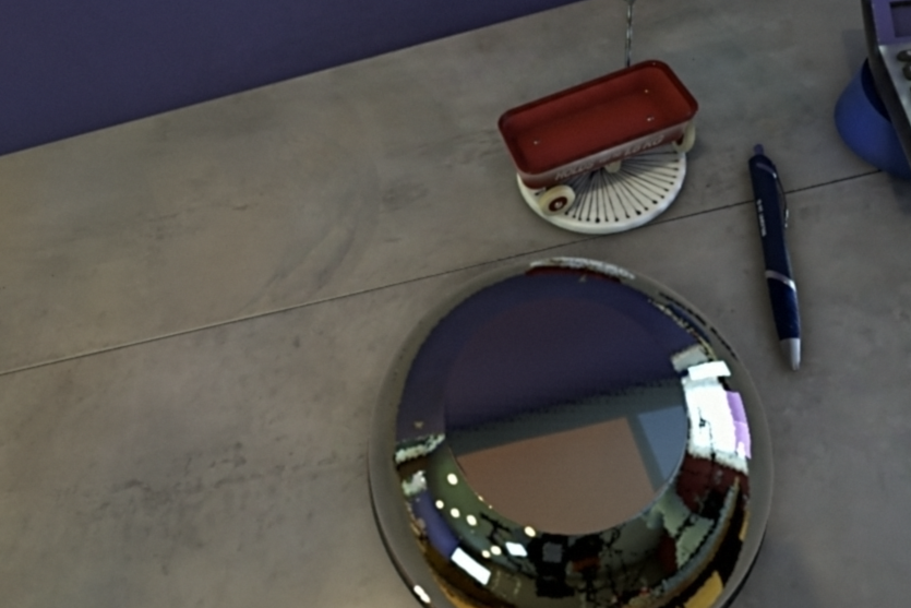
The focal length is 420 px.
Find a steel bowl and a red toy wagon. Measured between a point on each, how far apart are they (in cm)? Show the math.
Steel bowl: pixel (575, 501), depth ≈ 13.3 cm
Red toy wagon: pixel (604, 109), depth ≈ 25.0 cm
Offset in the image plane ≈ 19.4 cm
Depth offset = 25.0 − 13.3 = 11.7 cm
Distance = √(offset in the image plane² + depth offset²) = √(19.4² + 11.7²) = 22.7 cm
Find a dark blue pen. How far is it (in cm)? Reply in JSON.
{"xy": [770, 245], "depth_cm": 22.8}
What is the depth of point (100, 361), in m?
0.275
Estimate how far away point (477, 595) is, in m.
0.143
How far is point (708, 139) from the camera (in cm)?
27.2
